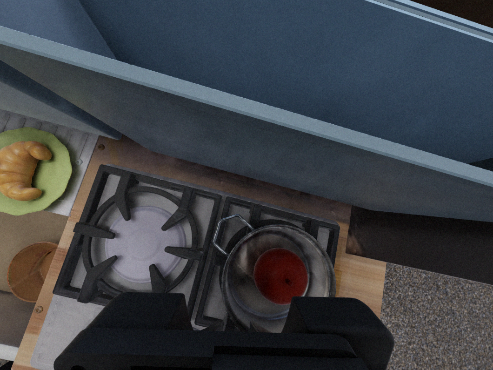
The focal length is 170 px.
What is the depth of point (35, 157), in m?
0.184
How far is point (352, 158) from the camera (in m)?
0.062
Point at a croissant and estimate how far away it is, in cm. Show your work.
Location: (17, 183)
Opposite edges: (7, 197), (22, 141)
Apparent size = √((22 - 7)² + (197 - 141)²) = 58 px
Physical size ≈ 6.0 cm
Depth = focal length × physical size / apparent size = 170 × 6.0 / 58 = 17.6 cm
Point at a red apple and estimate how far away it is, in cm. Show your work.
Location: (276, 281)
Opposite edges: (258, 290), (302, 261)
Apparent size = √((302 - 258)² + (290 - 261)²) = 53 px
Physical size ≈ 4.5 cm
Depth = focal length × physical size / apparent size = 170 × 4.5 / 53 = 14.4 cm
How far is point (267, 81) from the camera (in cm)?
9.2
